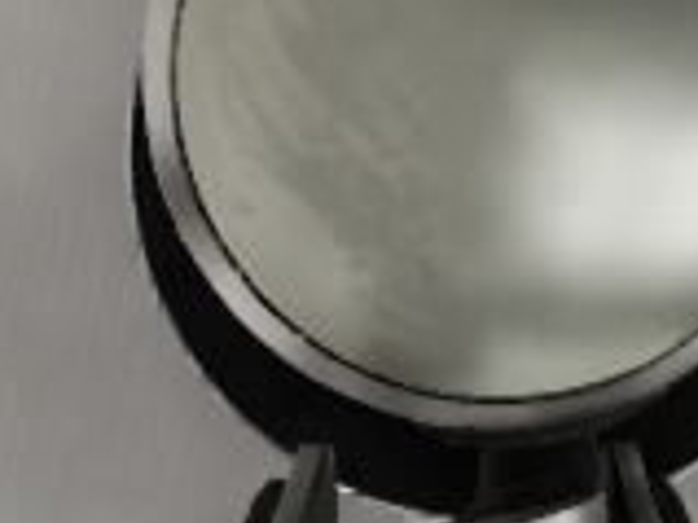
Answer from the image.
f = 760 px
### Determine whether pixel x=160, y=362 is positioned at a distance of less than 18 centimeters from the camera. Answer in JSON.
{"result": false}

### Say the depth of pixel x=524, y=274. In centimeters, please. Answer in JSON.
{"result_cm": 11.3}

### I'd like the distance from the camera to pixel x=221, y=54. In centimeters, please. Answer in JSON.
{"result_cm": 11.7}

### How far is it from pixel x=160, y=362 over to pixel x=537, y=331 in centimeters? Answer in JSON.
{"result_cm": 29.1}

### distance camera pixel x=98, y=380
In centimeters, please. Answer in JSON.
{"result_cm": 38.9}

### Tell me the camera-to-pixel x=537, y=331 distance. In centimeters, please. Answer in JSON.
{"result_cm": 11.5}

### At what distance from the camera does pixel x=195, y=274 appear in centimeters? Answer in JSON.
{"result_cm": 29.3}

